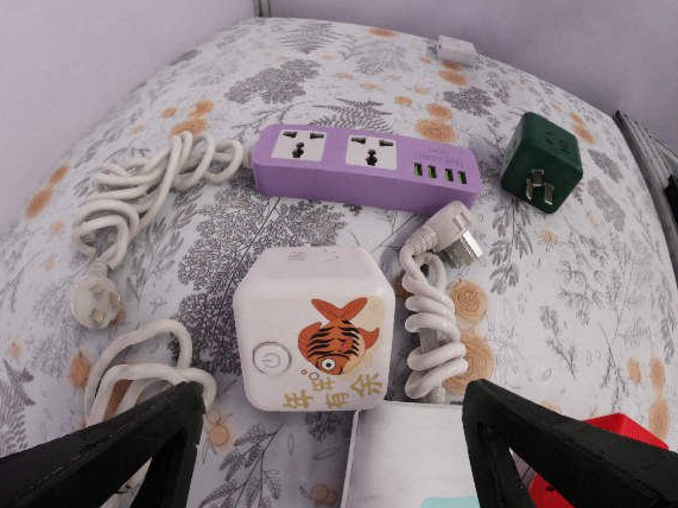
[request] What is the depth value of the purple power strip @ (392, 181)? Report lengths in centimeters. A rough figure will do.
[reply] 20 cm
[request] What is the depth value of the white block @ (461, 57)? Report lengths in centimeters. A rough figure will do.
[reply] 37 cm
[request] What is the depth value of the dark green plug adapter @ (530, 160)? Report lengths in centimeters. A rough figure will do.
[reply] 21 cm
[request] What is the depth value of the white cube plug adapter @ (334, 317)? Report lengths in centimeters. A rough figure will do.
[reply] 11 cm
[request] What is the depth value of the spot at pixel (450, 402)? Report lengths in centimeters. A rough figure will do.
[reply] 16 cm
